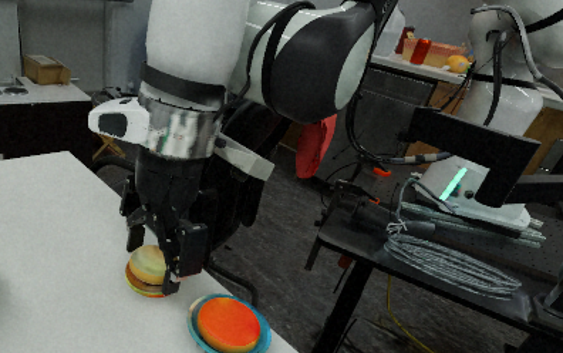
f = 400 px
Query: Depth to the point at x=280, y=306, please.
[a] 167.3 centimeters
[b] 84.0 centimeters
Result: a
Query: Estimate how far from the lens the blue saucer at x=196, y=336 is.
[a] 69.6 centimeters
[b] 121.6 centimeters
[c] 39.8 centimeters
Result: c
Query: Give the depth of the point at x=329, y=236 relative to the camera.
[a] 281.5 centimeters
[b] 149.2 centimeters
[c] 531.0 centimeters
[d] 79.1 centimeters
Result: d
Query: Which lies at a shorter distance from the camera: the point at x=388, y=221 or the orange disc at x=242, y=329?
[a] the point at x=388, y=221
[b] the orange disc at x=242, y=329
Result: b
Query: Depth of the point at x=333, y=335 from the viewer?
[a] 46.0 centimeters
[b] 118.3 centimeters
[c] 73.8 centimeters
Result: b
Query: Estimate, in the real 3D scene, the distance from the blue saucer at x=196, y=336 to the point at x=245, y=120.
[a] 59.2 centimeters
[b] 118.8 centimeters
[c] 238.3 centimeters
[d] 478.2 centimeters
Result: a
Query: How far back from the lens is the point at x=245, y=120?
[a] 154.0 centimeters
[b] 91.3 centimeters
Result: b
